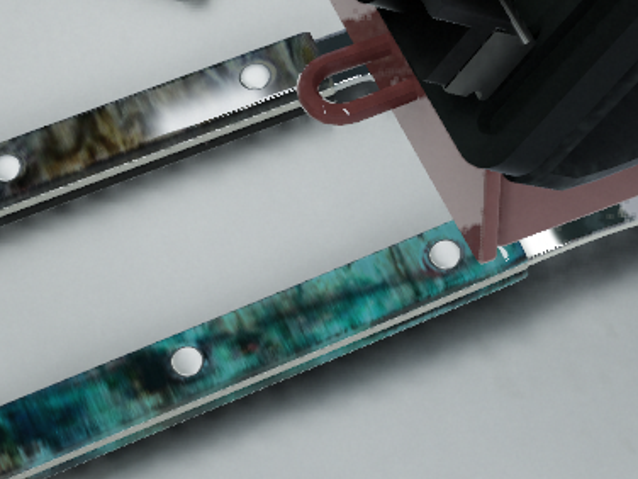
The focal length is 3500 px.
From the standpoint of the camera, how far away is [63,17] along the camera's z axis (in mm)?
633

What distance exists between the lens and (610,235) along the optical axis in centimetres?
59.6

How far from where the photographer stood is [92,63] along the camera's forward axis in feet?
2.056

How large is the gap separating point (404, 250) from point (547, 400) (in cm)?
3.4

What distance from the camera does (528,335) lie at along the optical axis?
23.11 inches

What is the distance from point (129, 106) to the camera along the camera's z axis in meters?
0.610

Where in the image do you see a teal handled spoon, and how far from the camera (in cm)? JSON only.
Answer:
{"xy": [187, 384], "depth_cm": 57.5}

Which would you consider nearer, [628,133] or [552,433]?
[628,133]

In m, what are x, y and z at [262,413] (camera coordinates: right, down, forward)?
(-0.009, 0.029, 0.584)

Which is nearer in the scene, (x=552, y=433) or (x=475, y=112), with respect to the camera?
(x=475, y=112)

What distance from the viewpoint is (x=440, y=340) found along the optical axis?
1.930ft

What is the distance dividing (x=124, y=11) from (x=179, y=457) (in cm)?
9.4

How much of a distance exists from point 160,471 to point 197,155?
6.3cm

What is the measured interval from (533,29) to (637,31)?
0.042ft

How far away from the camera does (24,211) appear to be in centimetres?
60.7

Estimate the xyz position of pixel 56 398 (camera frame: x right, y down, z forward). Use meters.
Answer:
(-0.043, 0.026, 0.577)

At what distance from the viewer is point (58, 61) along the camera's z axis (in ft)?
2.059
